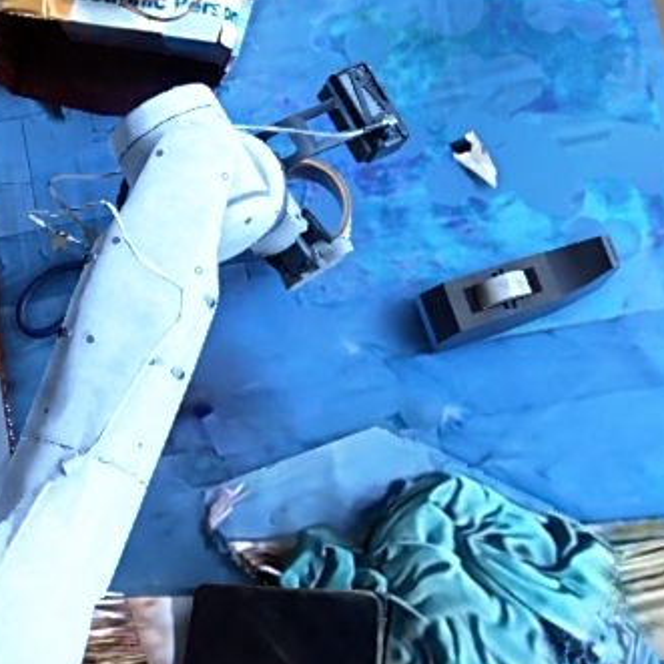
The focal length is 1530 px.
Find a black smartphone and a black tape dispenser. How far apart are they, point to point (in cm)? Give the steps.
Black smartphone: pixel (275, 640), depth ~ 116.3 cm
Black tape dispenser: pixel (482, 315), depth ~ 122.2 cm
Difference across the image ~ 29.4 cm
Depth difference = 122.2 - 116.3 = 5.9 cm
Distance = sqrt(difference across the image**2 + depth difference**2) = sqrt(29.4**2 + 5.9**2) = 30.0 cm
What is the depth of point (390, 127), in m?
1.083
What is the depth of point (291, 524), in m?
1.209
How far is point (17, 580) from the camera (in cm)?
84.4
